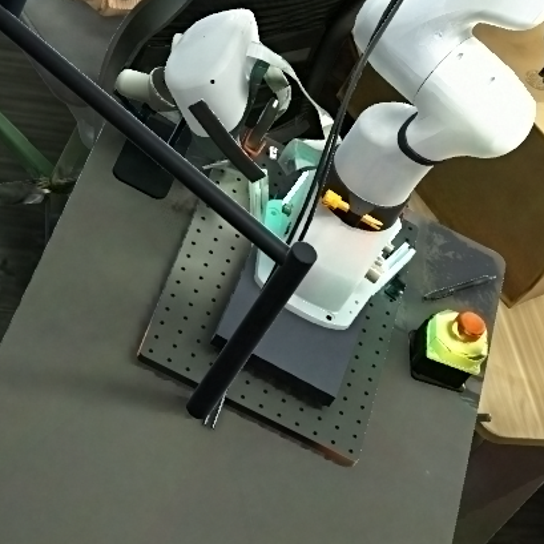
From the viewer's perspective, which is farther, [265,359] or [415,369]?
[415,369]

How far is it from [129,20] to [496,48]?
1.849 feet

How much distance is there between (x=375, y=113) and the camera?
232.5 centimetres

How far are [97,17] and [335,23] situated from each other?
0.398 metres

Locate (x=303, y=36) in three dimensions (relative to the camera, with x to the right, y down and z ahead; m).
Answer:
(0.053, -0.393, 3.099)

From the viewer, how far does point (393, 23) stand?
2224 millimetres

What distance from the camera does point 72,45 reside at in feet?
9.910

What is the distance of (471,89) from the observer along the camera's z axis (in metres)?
2.200

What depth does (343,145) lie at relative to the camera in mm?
2360

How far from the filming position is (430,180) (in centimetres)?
291.6

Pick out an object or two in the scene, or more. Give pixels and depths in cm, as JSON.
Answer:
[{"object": "headset", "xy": [220, 52], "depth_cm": 234.8}, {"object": "emergency stop button", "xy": [455, 351], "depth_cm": 243.3}]

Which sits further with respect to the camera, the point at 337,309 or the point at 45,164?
the point at 45,164

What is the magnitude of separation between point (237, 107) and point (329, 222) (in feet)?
0.615

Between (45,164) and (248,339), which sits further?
(45,164)

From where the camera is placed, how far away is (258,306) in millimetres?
2122

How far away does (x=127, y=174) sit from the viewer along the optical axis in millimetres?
2480

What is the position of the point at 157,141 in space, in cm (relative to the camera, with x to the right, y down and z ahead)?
(-12.9, -14.7, 209.7)

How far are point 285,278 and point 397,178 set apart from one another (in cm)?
31.0
